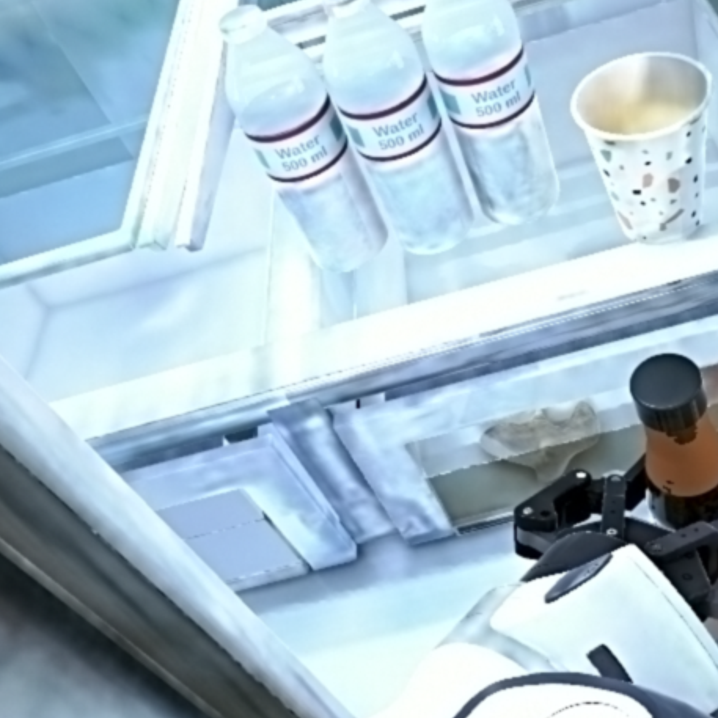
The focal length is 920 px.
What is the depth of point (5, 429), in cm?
28.9
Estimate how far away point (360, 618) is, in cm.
71.3
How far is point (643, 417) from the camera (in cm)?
47.2
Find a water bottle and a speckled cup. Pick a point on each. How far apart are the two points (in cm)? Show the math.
Water bottle: pixel (506, 161), depth ≈ 63.4 cm
Speckled cup: pixel (652, 190), depth ≈ 58.5 cm
Gap across the image ≈ 9.5 cm
Depth gap = 63.4 − 58.5 = 4.9 cm
Total distance = √(gap across the image² + depth gap²) = √(9.5² + 4.9²) = 10.7 cm
